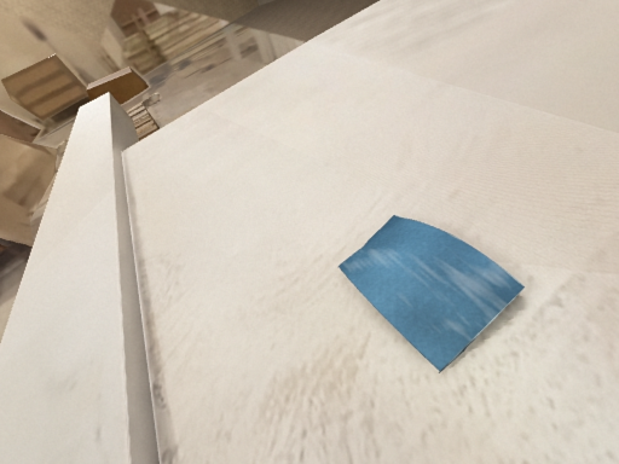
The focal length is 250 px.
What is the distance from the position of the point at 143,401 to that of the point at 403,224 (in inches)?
6.75

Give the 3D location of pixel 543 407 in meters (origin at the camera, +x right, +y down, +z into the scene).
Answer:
(0.085, 0.064, 0.092)

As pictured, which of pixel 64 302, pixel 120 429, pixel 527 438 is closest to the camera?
pixel 527 438

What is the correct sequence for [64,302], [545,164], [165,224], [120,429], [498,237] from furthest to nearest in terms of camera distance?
[165,224], [64,302], [545,164], [498,237], [120,429]

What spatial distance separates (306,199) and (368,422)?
146 mm

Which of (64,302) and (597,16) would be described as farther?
(597,16)

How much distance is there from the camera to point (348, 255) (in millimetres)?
159

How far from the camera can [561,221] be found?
13.2cm

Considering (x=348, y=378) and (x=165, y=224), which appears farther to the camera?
(x=165, y=224)

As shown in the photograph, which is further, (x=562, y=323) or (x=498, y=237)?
(x=498, y=237)

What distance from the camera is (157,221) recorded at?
25.0cm

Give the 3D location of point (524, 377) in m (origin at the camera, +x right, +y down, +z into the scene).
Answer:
(0.084, 0.057, 0.099)

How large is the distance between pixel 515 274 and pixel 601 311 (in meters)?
0.030

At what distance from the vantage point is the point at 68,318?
173 millimetres

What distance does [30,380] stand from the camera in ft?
0.489

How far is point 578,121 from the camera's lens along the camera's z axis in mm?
171

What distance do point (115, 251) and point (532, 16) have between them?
492mm

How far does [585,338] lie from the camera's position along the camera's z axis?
0.330 feet

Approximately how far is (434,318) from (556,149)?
0.145 m

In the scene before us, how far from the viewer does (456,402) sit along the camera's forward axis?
0.100 m

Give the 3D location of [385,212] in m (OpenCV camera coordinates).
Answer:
(0.051, -0.014, 0.172)

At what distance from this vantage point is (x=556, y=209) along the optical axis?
137 mm

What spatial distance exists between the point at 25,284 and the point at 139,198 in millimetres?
122
